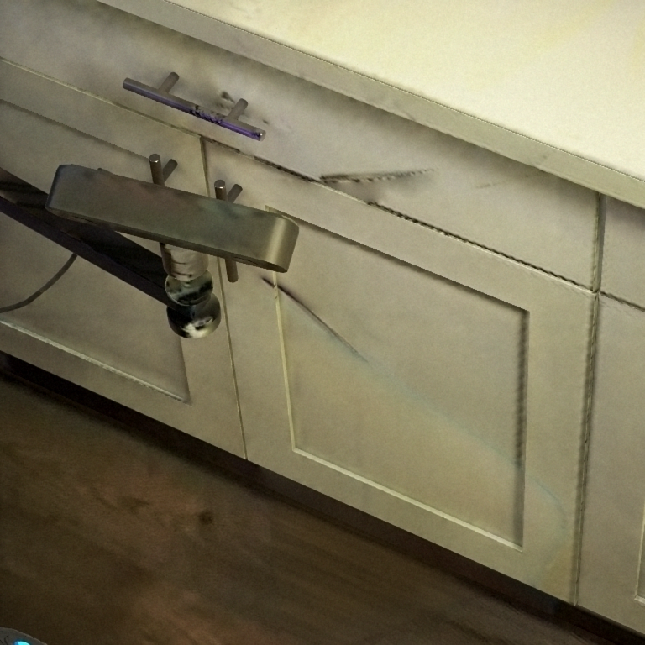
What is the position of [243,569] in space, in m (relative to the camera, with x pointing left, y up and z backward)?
(0.095, -0.295, -2.839)

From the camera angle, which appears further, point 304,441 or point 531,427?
point 304,441

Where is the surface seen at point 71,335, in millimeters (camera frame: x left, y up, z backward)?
(294, -15, -2792)

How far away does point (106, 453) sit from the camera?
9.672 ft

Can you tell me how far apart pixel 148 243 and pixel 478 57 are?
1.925ft

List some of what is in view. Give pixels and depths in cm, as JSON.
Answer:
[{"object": "door", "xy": [422, 359], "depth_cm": 243.7}]

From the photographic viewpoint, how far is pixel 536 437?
2429 millimetres

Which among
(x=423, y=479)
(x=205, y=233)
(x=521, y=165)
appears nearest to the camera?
(x=205, y=233)

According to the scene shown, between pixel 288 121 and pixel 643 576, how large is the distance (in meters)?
0.672

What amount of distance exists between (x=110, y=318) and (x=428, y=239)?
0.573 m

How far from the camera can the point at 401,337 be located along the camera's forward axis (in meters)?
2.425

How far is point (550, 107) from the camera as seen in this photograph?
2.037 metres

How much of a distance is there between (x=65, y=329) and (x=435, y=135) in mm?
790

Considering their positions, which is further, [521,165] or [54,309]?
[54,309]

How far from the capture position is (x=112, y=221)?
1.559 m

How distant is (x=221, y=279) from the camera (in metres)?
2.516

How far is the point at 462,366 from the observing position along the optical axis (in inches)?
94.82

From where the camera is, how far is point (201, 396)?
2.731m
